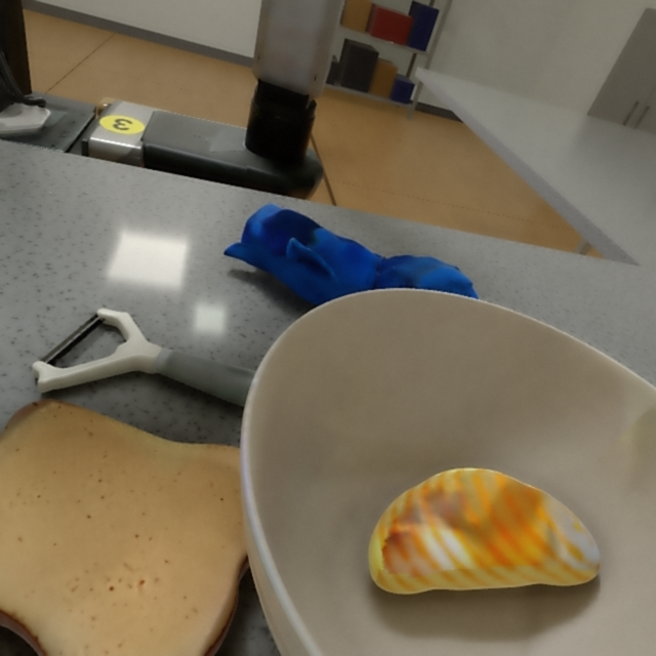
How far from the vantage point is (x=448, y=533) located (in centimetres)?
19.2

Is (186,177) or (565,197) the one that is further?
(565,197)

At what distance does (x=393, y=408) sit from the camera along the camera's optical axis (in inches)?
9.87

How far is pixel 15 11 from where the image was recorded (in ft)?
1.811

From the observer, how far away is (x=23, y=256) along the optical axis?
1.051ft

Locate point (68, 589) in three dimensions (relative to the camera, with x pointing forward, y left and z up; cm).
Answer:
(16.0, 8.6, -8.7)

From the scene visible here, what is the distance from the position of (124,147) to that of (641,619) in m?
0.576

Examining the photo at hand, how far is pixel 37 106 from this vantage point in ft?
1.936

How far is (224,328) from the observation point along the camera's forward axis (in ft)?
1.041

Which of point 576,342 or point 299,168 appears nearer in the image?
point 576,342

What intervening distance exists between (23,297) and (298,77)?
1.257 feet

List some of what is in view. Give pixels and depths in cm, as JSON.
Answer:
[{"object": "orange yellow bread", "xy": [492, 510], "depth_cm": 19.8}]

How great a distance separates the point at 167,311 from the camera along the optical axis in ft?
1.036

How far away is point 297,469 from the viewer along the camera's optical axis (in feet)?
0.688

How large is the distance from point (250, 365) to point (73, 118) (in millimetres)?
497

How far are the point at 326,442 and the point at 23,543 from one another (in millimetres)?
123

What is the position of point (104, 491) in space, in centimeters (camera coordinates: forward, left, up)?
(18.9, 8.7, -6.4)

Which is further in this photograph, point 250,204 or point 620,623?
point 250,204
